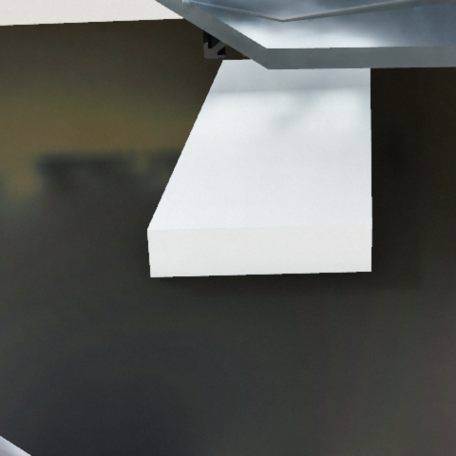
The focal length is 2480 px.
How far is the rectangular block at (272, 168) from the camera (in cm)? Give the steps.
Real size: about 8.9 cm
Edge pixels: (174, 168), (371, 168)
Size in pixels = 371 - 174 = 197 px
Depth = focal length * real size / size in pixels = 2480 * 8.9 / 197 = 112.0 cm
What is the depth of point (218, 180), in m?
1.120
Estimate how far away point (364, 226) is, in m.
1.100
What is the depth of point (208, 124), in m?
1.146
